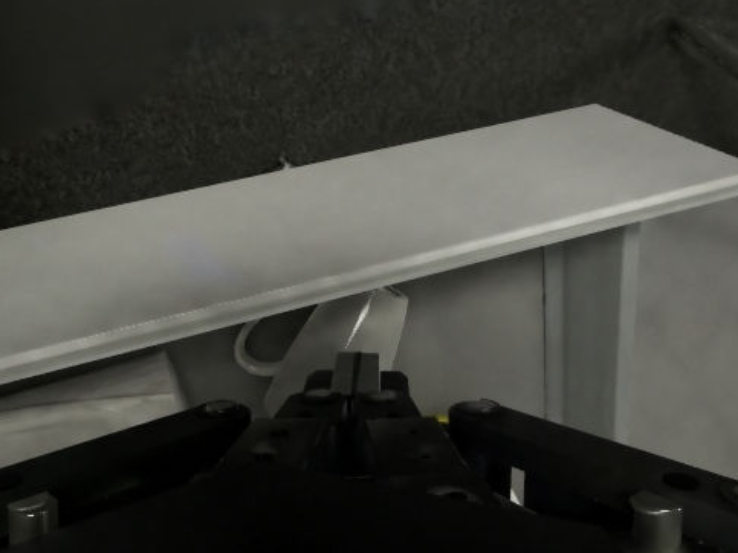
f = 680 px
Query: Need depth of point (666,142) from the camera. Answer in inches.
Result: 15.8 inches
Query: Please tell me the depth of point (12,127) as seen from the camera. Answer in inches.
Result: 39.6 inches
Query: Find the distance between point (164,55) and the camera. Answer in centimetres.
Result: 101.8 centimetres
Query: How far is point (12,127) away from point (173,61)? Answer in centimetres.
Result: 25.5 centimetres
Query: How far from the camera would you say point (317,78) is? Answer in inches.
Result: 43.1 inches
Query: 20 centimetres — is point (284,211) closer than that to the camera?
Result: No
